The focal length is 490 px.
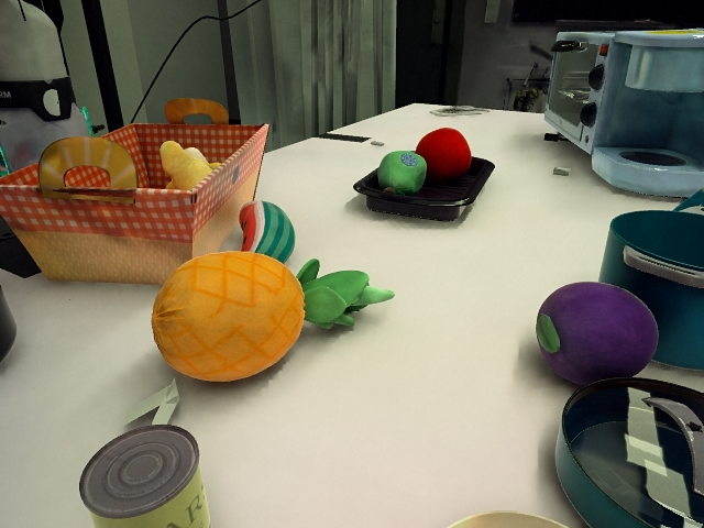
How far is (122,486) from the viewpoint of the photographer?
0.184 metres

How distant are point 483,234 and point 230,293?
35.4 cm

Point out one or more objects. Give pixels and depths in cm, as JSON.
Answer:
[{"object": "purple plush toy", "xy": [591, 351], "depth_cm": 29.9}, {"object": "small blue frying pan", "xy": [593, 507], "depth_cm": 22.7}, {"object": "orange pineapple toy", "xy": [257, 320], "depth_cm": 29.4}]

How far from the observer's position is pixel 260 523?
9.38 inches

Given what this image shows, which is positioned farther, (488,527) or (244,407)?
(244,407)

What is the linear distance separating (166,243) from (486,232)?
349mm

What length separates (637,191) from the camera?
2.244 feet

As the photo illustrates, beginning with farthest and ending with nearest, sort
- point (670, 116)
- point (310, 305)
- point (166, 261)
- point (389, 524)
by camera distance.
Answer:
point (670, 116) → point (166, 261) → point (310, 305) → point (389, 524)

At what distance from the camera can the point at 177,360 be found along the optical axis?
0.960ft

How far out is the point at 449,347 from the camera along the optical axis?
36.8 centimetres

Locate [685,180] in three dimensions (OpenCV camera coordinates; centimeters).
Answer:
(44.6, -11.1, 65.6)

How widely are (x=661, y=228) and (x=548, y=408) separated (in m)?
0.201

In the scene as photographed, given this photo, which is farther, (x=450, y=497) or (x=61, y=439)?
(x=61, y=439)

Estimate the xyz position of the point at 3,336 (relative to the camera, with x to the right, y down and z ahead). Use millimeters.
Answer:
(-231, 48, 326)

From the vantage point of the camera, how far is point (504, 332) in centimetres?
38.6

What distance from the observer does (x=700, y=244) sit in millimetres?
397

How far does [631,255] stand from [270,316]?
23.6 cm

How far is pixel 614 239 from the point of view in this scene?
35.7cm
